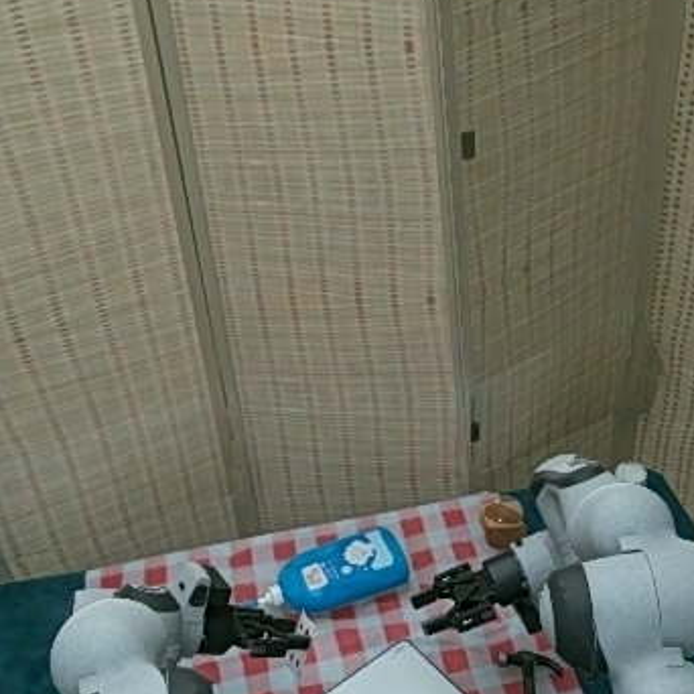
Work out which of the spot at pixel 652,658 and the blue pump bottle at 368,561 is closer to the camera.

Of the spot at pixel 652,658 and the blue pump bottle at 368,561, the shallower in depth is the spot at pixel 652,658.

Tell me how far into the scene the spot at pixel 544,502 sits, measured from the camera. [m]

The estimated depth of the spot at pixel 544,502 from the camera is 1.41 m.

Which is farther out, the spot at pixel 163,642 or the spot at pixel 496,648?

Comparing the spot at pixel 496,648 and the spot at pixel 163,642, the more distant object is the spot at pixel 496,648.

